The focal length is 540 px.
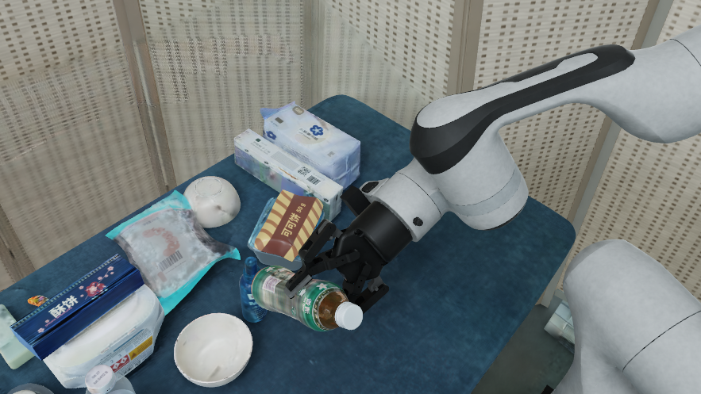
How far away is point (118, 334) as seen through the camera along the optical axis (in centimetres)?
78.8

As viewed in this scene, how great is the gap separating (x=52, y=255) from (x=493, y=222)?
1607mm

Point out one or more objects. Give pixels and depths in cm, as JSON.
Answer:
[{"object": "dark blue long box", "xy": [53, 321], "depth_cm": 74.5}, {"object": "round bowl", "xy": [217, 353], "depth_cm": 89.3}, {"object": "tea bottle", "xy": [320, 314], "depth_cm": 65.3}]

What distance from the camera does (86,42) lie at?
142.6 centimetres

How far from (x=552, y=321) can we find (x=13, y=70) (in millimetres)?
1760

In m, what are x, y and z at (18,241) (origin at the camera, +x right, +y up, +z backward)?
(-0.990, -0.132, -1.664)

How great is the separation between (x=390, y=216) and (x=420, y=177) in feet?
0.216

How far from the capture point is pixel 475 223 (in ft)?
2.178

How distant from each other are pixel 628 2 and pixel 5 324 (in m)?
1.359

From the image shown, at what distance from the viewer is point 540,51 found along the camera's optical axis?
120.1 cm

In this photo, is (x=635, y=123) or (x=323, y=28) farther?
(x=323, y=28)

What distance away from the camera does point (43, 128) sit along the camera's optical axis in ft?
4.903

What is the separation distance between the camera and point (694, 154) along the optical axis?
1.362 metres

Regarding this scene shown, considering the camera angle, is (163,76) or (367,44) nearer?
(367,44)

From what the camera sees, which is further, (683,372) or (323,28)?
(323,28)

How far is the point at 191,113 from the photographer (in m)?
1.686

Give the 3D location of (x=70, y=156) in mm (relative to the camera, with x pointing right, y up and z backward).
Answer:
(-811, 118, -1603)

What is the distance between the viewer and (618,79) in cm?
56.1
